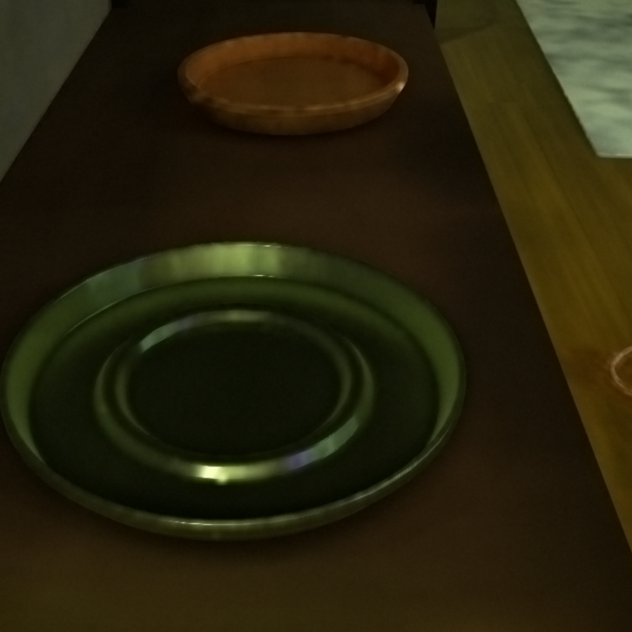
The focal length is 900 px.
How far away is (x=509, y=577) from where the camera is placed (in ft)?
1.070

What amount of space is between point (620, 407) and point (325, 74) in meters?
0.563

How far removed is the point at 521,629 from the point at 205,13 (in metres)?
0.760

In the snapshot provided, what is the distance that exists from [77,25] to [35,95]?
0.157 meters

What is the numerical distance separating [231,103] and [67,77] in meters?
0.212

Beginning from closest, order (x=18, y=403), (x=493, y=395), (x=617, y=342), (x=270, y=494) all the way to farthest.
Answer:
(x=270, y=494) < (x=18, y=403) < (x=493, y=395) < (x=617, y=342)

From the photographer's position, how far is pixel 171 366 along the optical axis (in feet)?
1.370

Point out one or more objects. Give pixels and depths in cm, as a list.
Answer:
- clay saucer (286, 67): 75.5 cm
- metal dish (119, 418): 37.9 cm

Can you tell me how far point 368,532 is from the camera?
1.121 ft

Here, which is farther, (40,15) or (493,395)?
(40,15)

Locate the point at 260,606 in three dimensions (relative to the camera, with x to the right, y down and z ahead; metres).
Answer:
(-0.019, 0.101, 0.312)

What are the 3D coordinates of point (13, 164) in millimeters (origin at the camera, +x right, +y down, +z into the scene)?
(-210, -105, 611)

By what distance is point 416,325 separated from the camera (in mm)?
439

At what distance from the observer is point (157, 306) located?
0.460 metres

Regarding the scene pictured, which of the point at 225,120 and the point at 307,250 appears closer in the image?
the point at 307,250

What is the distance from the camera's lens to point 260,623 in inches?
12.03

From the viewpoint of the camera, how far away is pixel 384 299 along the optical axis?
45.7 cm

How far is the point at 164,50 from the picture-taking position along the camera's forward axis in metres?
0.820
